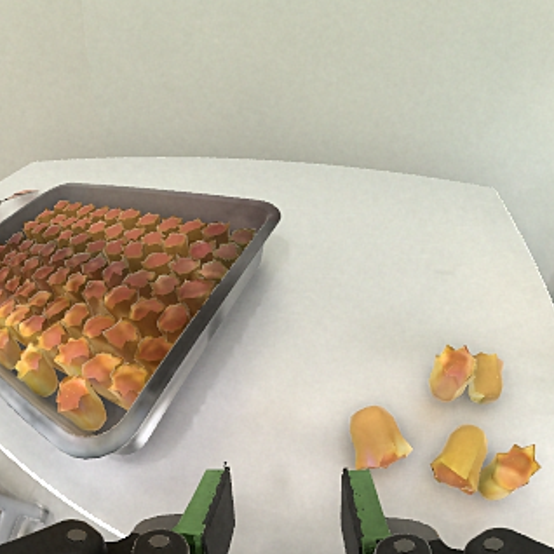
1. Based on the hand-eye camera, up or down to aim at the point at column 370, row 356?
up
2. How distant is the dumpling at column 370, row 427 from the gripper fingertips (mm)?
approximately 104 millimetres
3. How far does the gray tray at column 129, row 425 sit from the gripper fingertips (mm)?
approximately 103 millimetres
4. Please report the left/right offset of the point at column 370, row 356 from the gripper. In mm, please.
60 millimetres to the right
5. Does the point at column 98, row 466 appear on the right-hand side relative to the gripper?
no
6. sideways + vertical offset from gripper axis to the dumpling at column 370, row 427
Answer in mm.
46 millimetres to the right, 14 millimetres down
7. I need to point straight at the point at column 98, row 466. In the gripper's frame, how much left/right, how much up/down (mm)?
133 millimetres to the left, 56 millimetres down
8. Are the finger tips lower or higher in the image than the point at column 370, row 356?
lower
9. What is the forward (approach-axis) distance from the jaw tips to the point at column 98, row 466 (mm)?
approximately 86 millimetres
